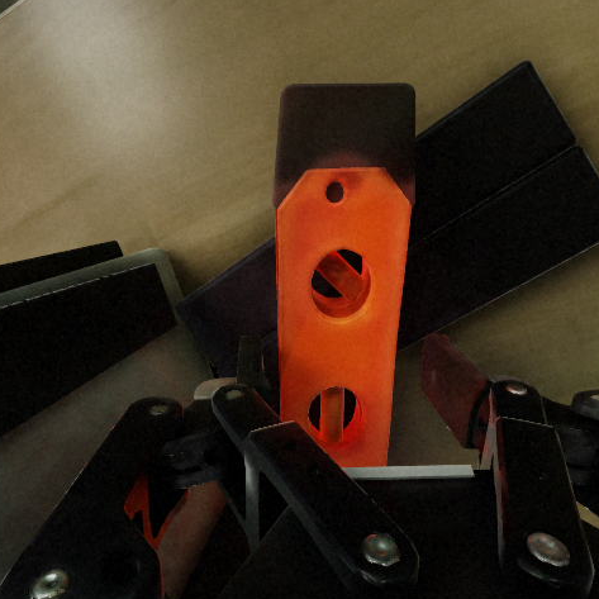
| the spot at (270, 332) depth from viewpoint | 7.5 in |
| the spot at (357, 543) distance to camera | 2.8 in |
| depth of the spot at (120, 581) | 2.9 in |
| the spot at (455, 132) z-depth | 6.4 in |
